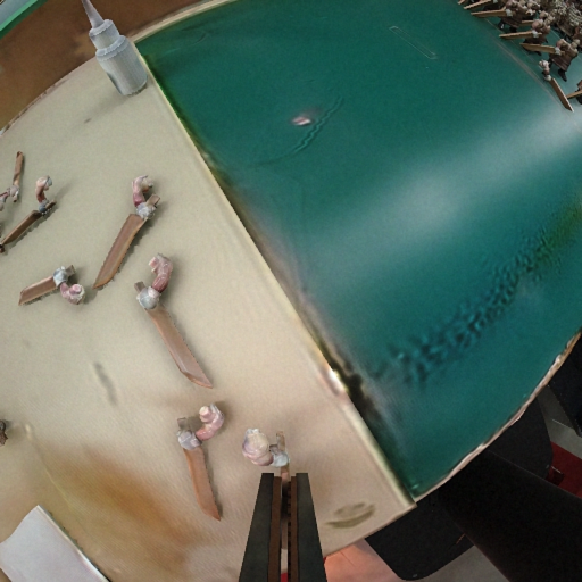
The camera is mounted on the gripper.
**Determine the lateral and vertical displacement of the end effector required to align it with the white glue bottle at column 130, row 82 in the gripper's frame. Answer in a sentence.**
The move is 4.2 inches left and 7.9 inches up.

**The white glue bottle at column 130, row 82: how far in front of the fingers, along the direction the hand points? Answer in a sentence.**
It's 4.1 inches.

